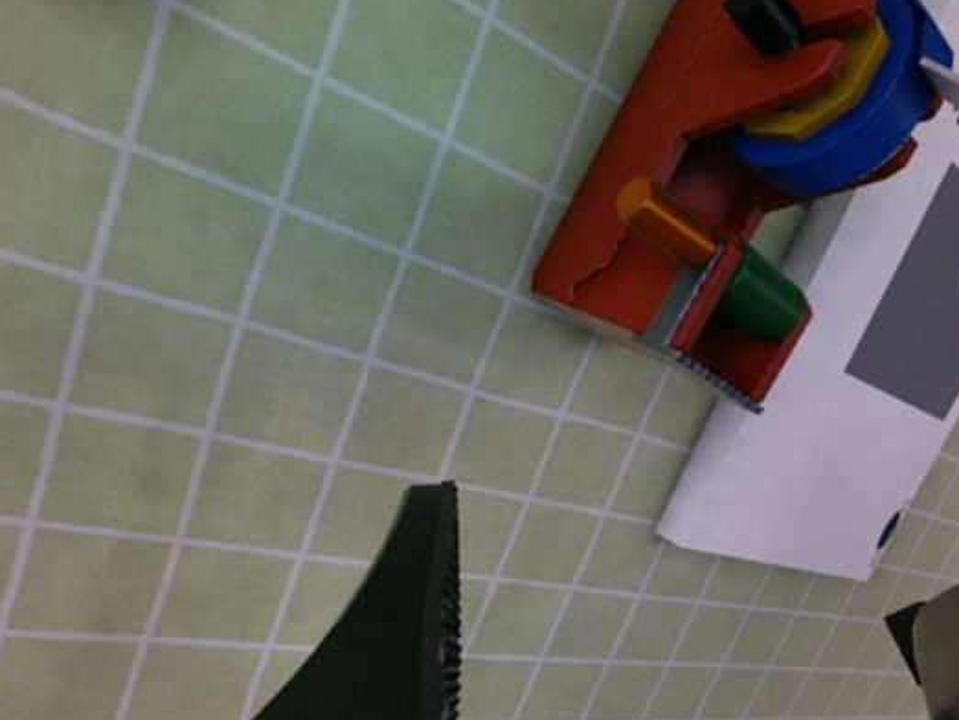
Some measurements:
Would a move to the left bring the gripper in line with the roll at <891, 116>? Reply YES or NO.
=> NO
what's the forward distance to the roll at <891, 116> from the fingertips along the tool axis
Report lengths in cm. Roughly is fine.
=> about 18 centimeters
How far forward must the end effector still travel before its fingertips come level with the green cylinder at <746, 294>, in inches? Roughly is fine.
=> about 6 inches
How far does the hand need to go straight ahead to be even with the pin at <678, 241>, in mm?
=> about 158 millimeters
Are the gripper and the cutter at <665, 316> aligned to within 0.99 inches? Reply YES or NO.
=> NO
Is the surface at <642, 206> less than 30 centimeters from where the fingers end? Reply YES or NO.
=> YES
